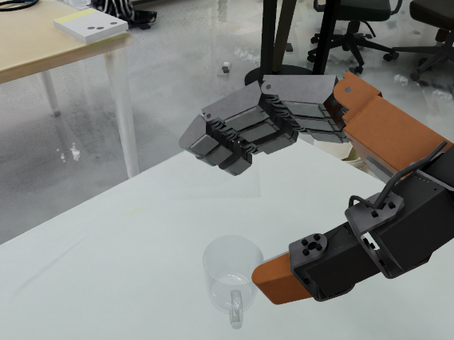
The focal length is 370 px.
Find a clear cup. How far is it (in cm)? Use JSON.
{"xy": [234, 273], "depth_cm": 55.0}
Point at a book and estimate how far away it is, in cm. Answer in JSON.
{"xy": [81, 29], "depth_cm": 137.6}
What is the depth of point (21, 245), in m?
0.614
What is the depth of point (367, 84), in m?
0.293
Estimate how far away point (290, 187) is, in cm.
71.4
